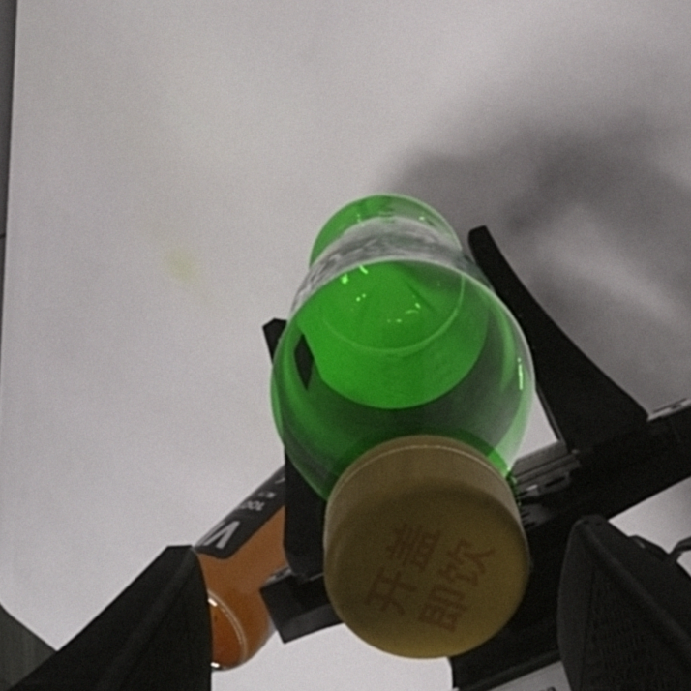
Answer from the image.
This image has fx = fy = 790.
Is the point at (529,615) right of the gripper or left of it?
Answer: right
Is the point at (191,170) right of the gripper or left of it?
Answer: left
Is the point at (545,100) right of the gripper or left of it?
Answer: right
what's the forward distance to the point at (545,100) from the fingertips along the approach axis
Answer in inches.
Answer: 9.0
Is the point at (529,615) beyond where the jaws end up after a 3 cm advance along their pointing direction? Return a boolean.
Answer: true
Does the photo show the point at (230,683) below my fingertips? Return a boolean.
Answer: true
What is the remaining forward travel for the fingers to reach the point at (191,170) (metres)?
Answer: 0.328
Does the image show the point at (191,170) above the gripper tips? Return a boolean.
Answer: true
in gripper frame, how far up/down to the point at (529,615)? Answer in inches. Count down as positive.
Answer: 2.6
